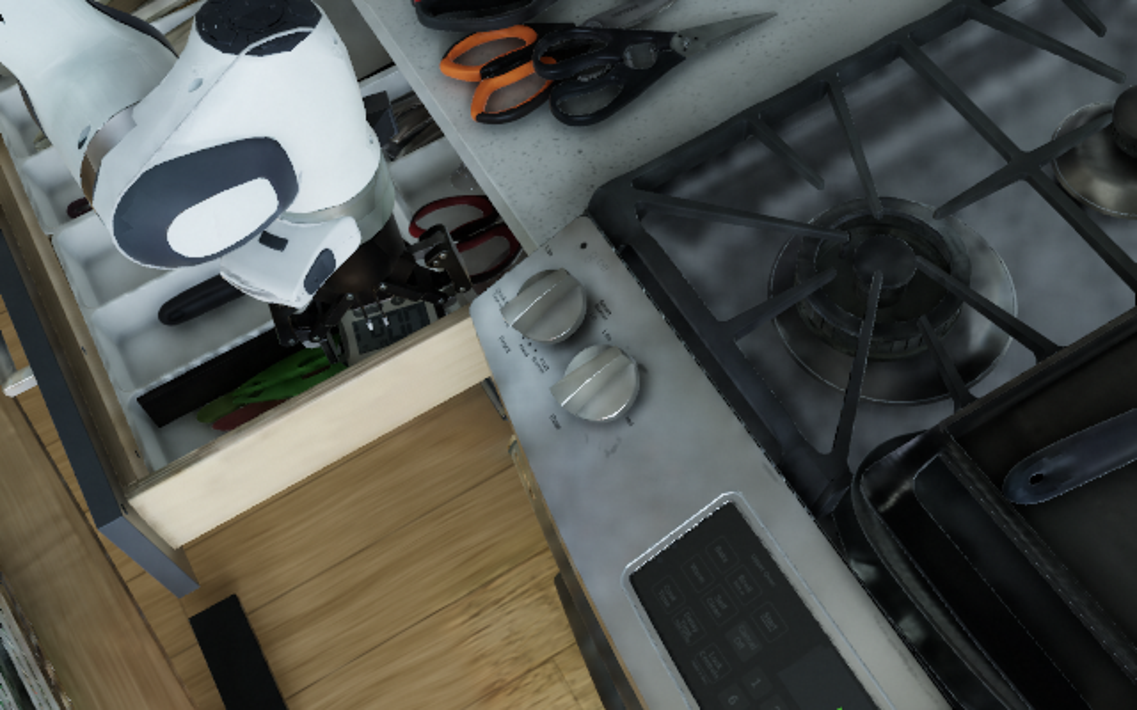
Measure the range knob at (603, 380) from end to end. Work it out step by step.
Physical span: about 5.4 cm
Edge pixels: (575, 415), (626, 353)
Span in the image = sqrt((626 - 575)^2 + (415 - 353)^2) = 80 px
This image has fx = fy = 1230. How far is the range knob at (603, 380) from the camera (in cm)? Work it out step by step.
Depth = focal length * physical span / span in the image = 1230 * 5.4 / 80 = 83.0 cm
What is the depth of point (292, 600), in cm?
172.6
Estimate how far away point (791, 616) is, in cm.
72.8
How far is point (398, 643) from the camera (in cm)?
168.3
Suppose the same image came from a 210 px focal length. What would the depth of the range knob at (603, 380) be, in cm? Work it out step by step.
Depth = focal length * physical span / span in the image = 210 * 5.4 / 80 = 14.2 cm
